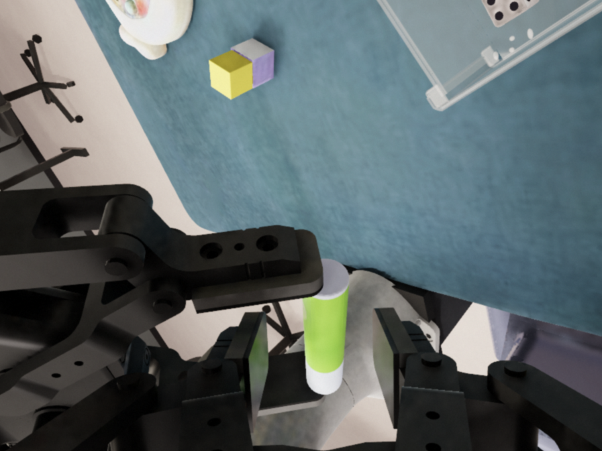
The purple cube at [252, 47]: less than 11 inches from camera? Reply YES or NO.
NO
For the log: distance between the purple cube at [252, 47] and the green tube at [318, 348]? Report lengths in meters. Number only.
0.450
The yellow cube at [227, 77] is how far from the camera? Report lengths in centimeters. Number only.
49.6
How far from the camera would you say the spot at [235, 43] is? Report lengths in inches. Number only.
22.3
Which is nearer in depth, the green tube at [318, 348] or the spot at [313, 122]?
green tube at [318, 348]
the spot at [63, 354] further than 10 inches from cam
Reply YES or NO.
NO
